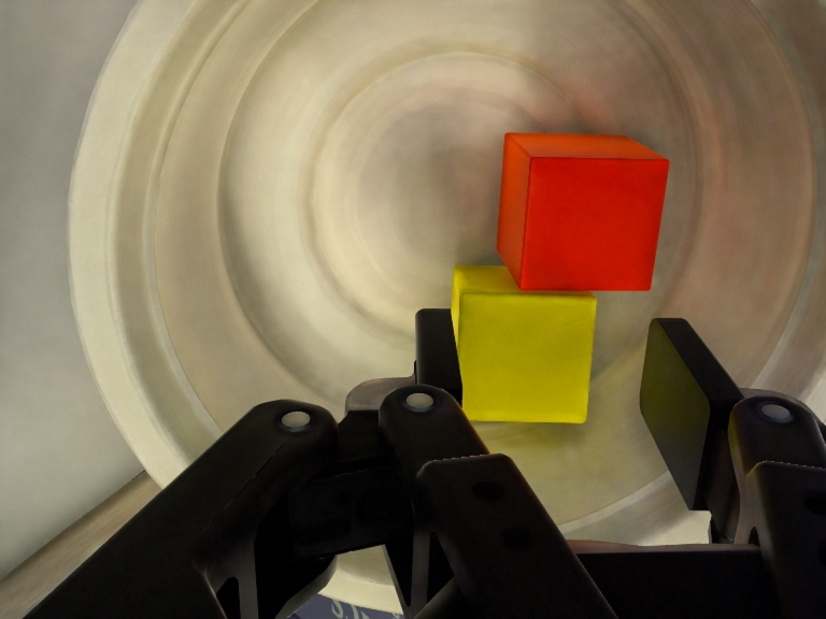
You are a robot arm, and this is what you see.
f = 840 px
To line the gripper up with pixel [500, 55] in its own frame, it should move 1 centimetre left and 6 centimetres up.
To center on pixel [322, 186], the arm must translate left.
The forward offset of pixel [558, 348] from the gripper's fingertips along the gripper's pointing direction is 1 centimetre.
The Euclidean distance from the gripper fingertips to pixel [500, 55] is 7 centimetres.
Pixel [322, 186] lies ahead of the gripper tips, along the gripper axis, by 4 centimetres.
